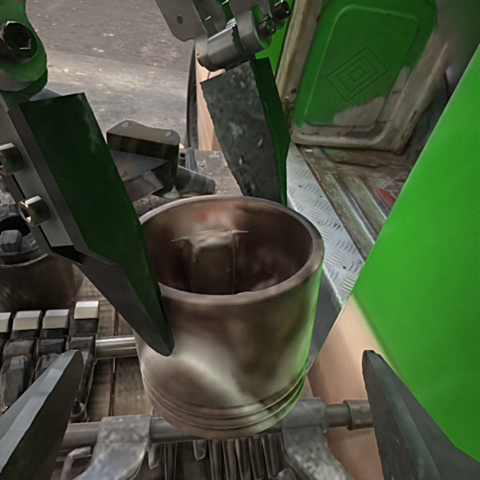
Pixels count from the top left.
Forward gap along the tool axis between gripper tips and point column 239, row 36? In m, please. Just the number.
0.052

Please find the distance between point column 105, row 310 and the gripper's fingertips. In m, please. Just the number.
0.241

Side of point column 81, row 441 with respect to the end effector: left or right?
left

Still short of point column 81, row 441 after the jaws advance 0.02 metres straight ahead? (yes/no)
Yes

